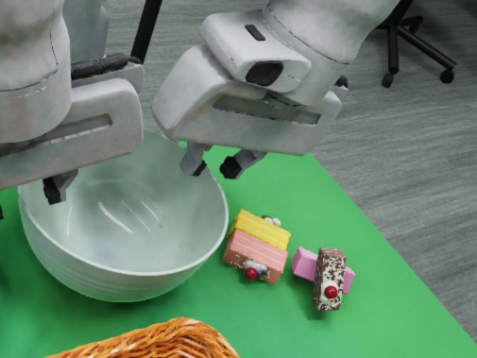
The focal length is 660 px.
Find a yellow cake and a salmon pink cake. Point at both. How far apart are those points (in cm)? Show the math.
Yellow cake: pixel (254, 223), depth ≈ 74.2 cm
Salmon pink cake: pixel (251, 248), depth ≈ 71.4 cm
Difference in the image plane ≈ 2.8 cm
Depth difference = 74.2 − 71.4 = 2.8 cm
Straight-line distance = √(difference in the image plane² + depth difference²) = √(2.8² + 2.8²) = 4.0 cm
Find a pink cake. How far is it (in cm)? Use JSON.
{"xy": [298, 264], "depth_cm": 71.3}
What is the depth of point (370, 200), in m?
2.084
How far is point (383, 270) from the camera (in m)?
0.793
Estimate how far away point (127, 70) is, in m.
0.488
